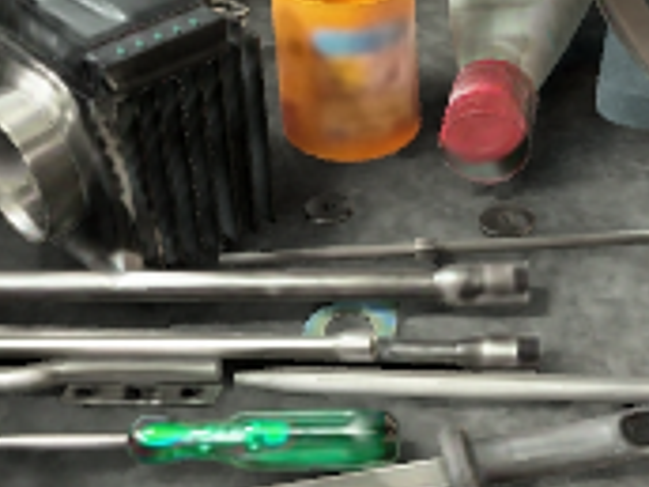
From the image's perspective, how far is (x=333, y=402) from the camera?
0.443 meters

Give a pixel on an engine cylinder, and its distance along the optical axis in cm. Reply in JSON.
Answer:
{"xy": [149, 88], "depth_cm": 45.7}

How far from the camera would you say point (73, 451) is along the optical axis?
1.434ft

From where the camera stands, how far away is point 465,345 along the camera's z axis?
0.440 meters

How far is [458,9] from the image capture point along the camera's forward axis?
1.939ft

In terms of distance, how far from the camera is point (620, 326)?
0.458m

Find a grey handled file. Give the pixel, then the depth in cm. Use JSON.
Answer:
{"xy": [564, 451], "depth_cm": 39.7}

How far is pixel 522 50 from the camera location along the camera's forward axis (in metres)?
0.552

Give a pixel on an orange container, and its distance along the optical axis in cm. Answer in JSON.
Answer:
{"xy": [375, 69], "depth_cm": 53.6}

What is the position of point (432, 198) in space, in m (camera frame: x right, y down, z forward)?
(0.045, -0.019, 0.537)

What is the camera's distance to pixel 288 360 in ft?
1.518

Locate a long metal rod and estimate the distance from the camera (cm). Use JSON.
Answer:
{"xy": [533, 383], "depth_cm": 42.6}

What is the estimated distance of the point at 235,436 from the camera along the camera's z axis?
41.1 centimetres
